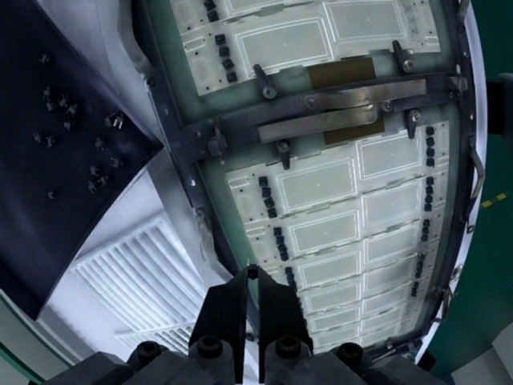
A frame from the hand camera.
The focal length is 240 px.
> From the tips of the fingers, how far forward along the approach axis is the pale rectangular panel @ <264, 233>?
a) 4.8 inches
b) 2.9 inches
b
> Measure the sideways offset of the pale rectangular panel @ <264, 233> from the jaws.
Right by 0.3 inches
